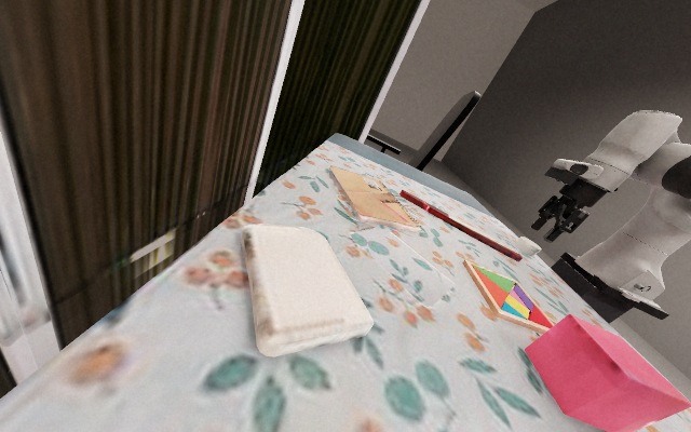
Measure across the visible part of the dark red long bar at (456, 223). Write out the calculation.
Physical span ≈ 33.0 cm
Edges: (400, 193), (522, 259)
Span in pixels = √((522 − 400)² + (259 − 193)²) = 139 px
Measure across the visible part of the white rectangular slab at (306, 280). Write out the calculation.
Physical span ≈ 9.5 cm
Edges: (250, 293), (345, 272)
Span in pixels = √((345 − 250)² + (293 − 272)²) = 97 px
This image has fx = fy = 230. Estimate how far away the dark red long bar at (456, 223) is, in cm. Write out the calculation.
Distance = focal length × physical span ÷ span in pixels = 230 × 33.0 ÷ 139 = 54.6 cm
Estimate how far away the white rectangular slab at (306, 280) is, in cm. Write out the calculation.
Distance = focal length × physical span ÷ span in pixels = 230 × 9.5 ÷ 97 = 22.5 cm
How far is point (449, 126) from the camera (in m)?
1.032
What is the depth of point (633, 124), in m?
0.509
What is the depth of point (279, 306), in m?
0.185
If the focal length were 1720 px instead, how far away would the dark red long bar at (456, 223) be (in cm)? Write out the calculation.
Distance = focal length × physical span ÷ span in pixels = 1720 × 33.0 ÷ 139 = 408.3 cm
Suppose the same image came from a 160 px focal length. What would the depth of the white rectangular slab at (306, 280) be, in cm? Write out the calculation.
Distance = focal length × physical span ÷ span in pixels = 160 × 9.5 ÷ 97 = 15.7 cm
